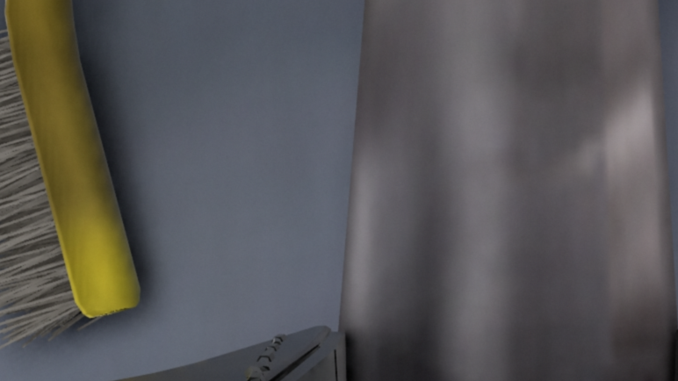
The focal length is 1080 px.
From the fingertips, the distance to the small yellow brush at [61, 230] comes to 3 inches.
